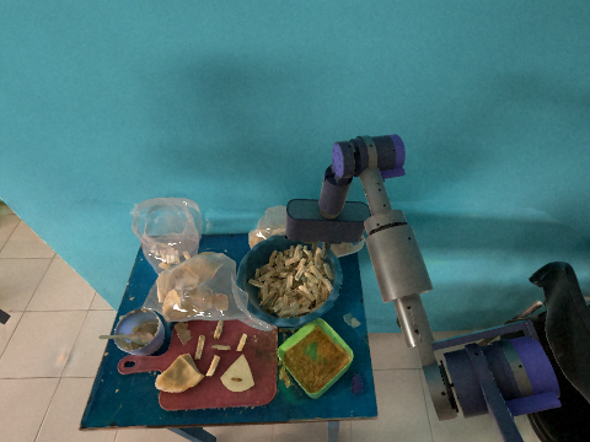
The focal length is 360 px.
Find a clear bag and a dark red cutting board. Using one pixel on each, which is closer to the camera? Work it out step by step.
Clear bag: pixel (173, 222), depth ≈ 94.8 cm
Dark red cutting board: pixel (209, 395), depth ≈ 75.2 cm
Compare the depths: 75.2 < 94.8
Answer: dark red cutting board
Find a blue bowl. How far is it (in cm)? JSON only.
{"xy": [263, 253], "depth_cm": 89.8}
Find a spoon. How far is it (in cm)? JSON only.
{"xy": [139, 335], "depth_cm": 80.7}
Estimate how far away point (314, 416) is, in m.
0.73
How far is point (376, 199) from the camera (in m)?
0.53
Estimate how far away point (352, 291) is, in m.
0.90
